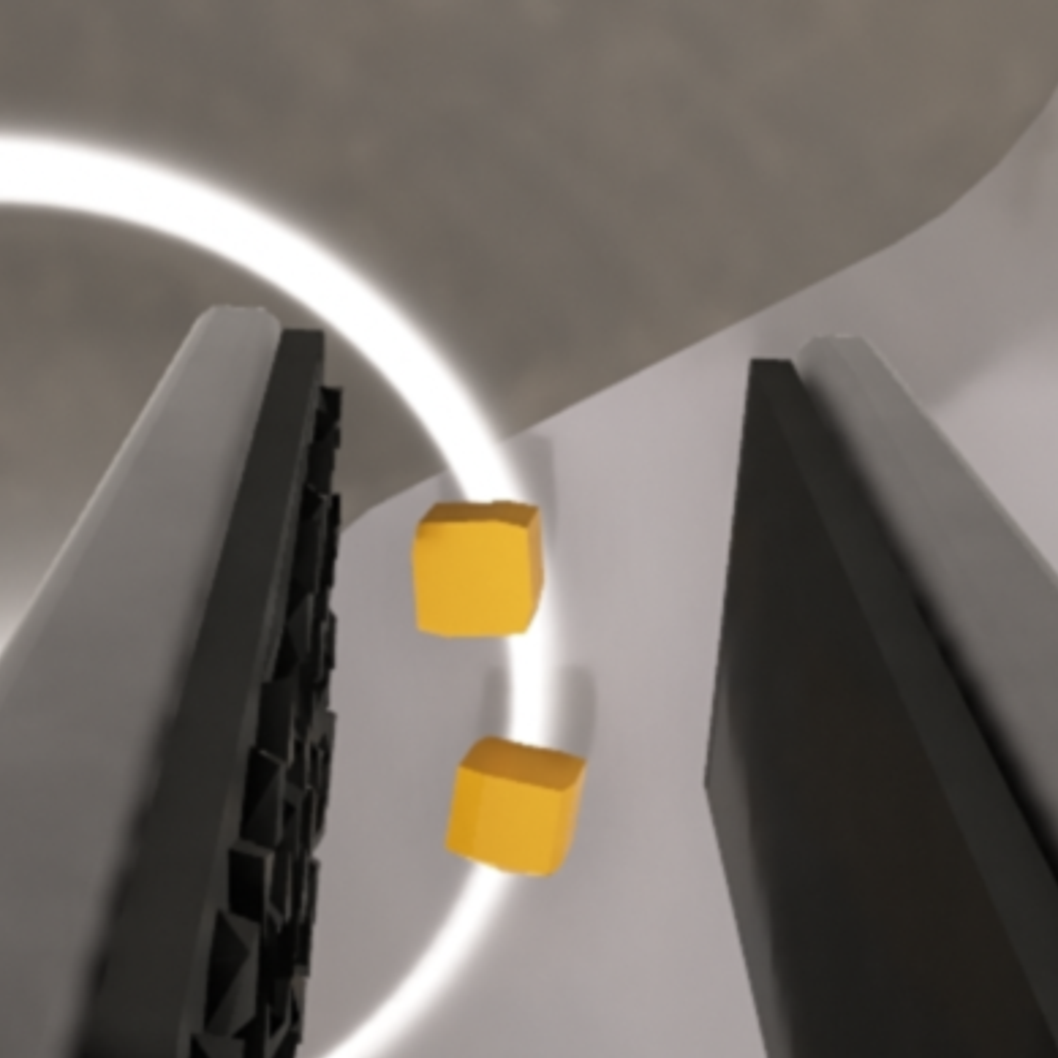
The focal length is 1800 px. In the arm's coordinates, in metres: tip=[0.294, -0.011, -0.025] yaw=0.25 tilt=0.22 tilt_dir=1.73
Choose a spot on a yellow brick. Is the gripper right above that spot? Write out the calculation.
Yellow brick: pixel (501, 558)
Where the gripper would land: (500, 466)
Gap right in the image: about 0.000 m
Gap up in the image: about -0.004 m
Image right, in the arm's axes = (cos(yaw), sin(yaw)) = (cos(0.25), sin(0.25)) = (0.969, 0.247)
Image up, in the arm's axes = (-sin(yaw), cos(yaw)) = (-0.247, 0.969)
Move = gap right * image right + gap up * image up = 0.000 * (0.969, 0.247) + (-0.004) * (-0.247, 0.969) = (0.001, -0.004) m
New position = tip + move = (0.294, -0.011) + (0.001, -0.004) = (0.295, -0.015) m
Length of the move = sqrt(0.001^2 + (-0.004)^2) = 0.004 m
Lined up (within 0.02 m)? 0.004 < 0.02, so yes
